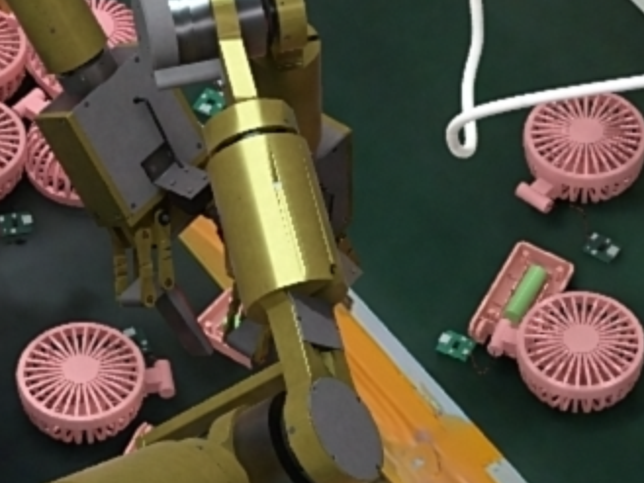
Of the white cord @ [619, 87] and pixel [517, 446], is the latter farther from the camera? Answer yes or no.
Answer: Yes.
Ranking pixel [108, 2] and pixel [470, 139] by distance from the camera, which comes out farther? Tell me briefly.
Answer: I'd go with pixel [108, 2].
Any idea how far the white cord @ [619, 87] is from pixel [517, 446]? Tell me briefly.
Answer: About 0.62 metres.
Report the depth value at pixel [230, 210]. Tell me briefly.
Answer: Estimated at 2.92 metres.
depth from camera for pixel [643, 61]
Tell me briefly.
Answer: Approximately 3.60 metres.
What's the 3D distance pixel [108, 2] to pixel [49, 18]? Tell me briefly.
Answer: The distance is about 0.41 metres.
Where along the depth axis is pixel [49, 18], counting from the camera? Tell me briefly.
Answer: About 3.16 metres.
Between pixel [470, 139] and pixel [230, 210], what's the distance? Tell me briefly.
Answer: About 0.16 metres, straight-line.
